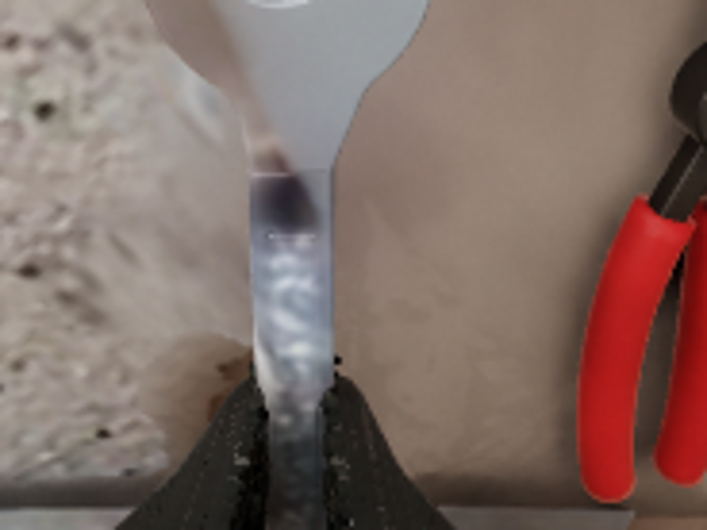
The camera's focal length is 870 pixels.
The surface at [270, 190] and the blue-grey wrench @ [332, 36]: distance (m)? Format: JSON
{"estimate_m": 0.023}
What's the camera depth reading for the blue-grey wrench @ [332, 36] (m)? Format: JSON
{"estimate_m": 0.098}
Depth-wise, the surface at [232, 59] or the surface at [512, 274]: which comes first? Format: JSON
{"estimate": "surface at [232, 59]"}
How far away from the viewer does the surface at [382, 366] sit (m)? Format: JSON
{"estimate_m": 0.216}
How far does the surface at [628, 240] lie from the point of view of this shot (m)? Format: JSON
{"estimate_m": 0.195}
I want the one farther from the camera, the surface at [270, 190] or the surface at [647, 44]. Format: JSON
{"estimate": "surface at [647, 44]"}
